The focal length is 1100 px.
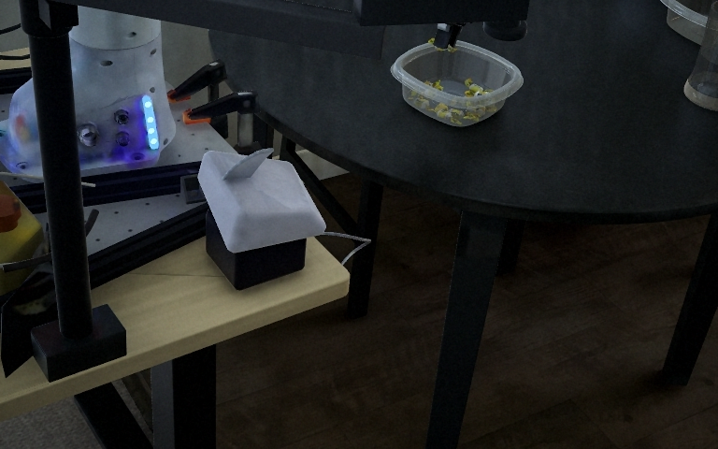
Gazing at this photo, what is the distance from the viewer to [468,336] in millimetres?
1670

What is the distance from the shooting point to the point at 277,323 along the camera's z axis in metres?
2.362

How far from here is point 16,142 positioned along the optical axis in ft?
4.323

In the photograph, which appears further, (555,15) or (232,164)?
(555,15)

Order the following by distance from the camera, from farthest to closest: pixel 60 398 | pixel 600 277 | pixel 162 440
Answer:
1. pixel 600 277
2. pixel 162 440
3. pixel 60 398

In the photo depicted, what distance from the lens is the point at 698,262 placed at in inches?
85.09

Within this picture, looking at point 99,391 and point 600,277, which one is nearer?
point 99,391

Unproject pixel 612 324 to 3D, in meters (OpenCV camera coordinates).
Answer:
(0.566, 0.222, 2.453)

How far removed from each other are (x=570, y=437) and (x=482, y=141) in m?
0.817

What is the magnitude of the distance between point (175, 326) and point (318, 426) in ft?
3.307

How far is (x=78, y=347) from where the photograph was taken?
108.6 cm

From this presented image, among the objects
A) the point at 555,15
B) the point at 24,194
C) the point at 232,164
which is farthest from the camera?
the point at 555,15

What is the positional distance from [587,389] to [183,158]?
46.68 inches

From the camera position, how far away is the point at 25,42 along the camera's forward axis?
86.50 inches

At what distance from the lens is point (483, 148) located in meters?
1.581

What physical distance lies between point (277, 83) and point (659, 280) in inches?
50.62

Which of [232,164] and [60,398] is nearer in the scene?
[60,398]

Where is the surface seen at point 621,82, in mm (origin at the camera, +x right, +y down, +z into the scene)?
(425, -230, 1783)

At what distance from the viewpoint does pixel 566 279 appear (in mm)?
2570

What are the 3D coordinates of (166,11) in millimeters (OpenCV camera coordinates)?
(-146, -162, 836)

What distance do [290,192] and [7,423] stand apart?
3.654 feet

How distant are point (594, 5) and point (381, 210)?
880 millimetres

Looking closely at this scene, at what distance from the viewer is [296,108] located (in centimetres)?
162.7
